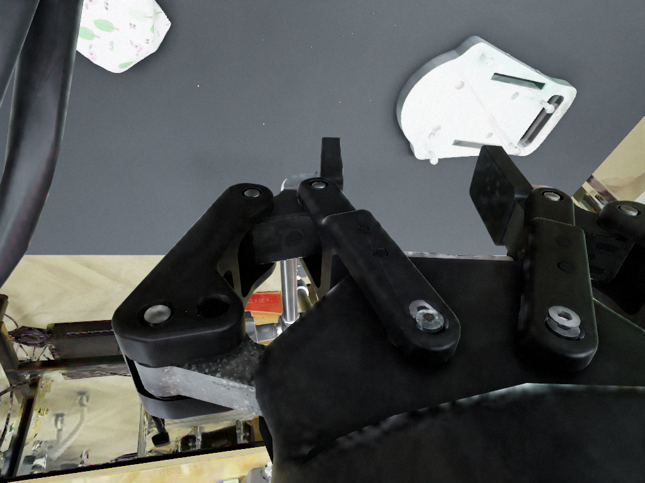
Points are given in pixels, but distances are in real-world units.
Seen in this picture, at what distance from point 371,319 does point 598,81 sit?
769 mm

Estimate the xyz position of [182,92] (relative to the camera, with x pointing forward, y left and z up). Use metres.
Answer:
(0.533, 0.178, 0.190)

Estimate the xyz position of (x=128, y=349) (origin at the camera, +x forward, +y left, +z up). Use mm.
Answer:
(76, 35, -20)

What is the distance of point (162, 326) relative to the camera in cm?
7.5

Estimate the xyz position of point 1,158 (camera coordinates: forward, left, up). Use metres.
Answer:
(0.548, 0.422, 0.109)

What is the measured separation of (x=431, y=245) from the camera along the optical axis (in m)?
0.901

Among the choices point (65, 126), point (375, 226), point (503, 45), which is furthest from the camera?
point (503, 45)

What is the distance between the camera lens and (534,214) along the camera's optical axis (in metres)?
0.110

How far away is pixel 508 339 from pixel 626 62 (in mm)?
772

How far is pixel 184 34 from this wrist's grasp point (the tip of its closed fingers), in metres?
0.424

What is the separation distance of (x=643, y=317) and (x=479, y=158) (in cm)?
7.6

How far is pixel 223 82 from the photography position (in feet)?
1.750

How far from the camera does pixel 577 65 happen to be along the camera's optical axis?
24.76 inches

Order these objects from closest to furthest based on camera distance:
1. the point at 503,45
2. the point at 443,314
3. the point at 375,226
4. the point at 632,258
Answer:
the point at 443,314, the point at 375,226, the point at 632,258, the point at 503,45

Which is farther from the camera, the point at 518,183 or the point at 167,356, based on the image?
the point at 518,183

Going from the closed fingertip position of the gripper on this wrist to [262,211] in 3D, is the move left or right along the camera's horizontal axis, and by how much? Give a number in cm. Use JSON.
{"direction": "left", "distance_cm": 4.9}

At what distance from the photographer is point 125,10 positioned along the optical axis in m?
0.422

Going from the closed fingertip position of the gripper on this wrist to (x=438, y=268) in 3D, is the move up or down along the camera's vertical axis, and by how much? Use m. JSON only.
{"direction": "down", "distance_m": 0.039}

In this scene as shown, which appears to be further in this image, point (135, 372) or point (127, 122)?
point (127, 122)

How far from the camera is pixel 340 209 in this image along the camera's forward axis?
10.8 centimetres

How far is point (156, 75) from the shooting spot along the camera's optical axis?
0.509 metres

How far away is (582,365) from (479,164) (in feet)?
0.337

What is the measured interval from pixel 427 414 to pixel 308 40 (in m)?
0.544

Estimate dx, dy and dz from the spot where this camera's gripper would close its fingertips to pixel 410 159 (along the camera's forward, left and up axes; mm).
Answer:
(535, -114, 106)

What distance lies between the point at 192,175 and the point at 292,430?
61.4cm

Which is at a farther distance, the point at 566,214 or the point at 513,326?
the point at 566,214

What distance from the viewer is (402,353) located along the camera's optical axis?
0.074 metres
